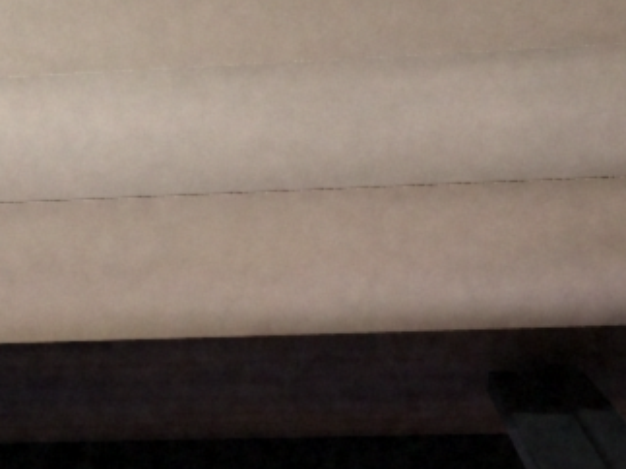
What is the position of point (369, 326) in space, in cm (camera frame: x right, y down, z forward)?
(0.7, 1.1, 13.2)

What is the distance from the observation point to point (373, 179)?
0.457ft

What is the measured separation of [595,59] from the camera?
14.5 centimetres

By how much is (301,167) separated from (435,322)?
2.7 centimetres

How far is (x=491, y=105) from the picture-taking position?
14.3 centimetres

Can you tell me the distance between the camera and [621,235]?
0.446ft

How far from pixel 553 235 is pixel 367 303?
0.024 metres

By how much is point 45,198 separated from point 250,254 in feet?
0.093

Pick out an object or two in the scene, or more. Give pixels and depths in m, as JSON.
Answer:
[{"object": "wooden plank", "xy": [468, 142], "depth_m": 0.141}]

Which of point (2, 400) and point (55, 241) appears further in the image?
point (2, 400)

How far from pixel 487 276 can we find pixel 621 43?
37mm

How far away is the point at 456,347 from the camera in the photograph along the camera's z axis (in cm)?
13.9

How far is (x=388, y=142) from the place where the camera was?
141 mm

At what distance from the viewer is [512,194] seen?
0.453 feet

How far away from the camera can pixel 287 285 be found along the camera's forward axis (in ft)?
0.440

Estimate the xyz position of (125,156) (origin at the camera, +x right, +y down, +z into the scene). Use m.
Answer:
(-0.025, -0.010, 0.141)
